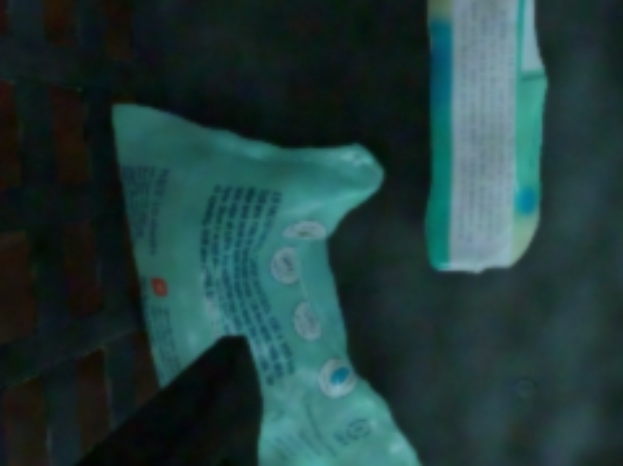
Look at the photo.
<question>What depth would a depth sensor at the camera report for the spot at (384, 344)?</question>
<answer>8.7 inches</answer>
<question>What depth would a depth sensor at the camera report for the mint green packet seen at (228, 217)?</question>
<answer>6.8 inches</answer>
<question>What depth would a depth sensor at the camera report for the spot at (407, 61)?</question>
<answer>8.1 inches</answer>
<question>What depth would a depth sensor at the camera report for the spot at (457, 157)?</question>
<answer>6.1 inches</answer>
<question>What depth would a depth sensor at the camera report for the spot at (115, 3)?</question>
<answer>10.4 inches</answer>
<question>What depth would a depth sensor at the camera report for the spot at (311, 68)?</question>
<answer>8.5 inches</answer>
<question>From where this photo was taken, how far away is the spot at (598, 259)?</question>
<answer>7.7 inches</answer>
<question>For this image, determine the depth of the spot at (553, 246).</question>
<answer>7.9 inches</answer>
